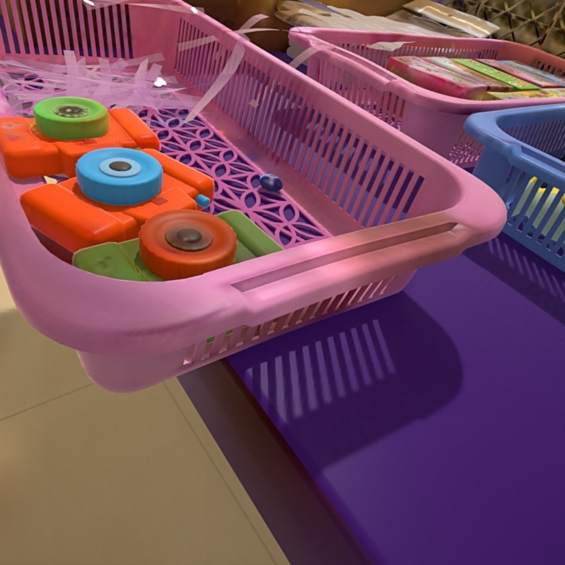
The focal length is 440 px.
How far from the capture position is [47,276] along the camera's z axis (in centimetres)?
7.4

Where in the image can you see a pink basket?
(111, 338)

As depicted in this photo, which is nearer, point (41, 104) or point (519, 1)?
point (41, 104)

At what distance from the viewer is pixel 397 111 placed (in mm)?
229

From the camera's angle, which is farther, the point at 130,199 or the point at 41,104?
the point at 41,104

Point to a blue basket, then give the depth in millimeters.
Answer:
(503, 153), 178 millimeters

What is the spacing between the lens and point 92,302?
0.07m

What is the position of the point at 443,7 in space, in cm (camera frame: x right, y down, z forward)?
(16.3, -27.8, 44.4)

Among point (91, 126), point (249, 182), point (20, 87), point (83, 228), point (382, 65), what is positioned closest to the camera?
point (83, 228)

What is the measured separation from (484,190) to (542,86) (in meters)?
0.27

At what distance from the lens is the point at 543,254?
0.19 m

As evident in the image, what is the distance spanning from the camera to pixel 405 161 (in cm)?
15.6

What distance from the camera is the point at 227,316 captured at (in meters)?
0.08

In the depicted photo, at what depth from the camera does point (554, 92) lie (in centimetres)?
31.7

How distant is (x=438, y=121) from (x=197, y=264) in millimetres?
159

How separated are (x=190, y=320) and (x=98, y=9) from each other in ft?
0.89

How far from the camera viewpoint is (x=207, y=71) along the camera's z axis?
0.830ft

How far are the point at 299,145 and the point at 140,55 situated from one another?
0.515ft

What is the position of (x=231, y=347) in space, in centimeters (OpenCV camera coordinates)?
(-1.4, 1.7, 11.6)
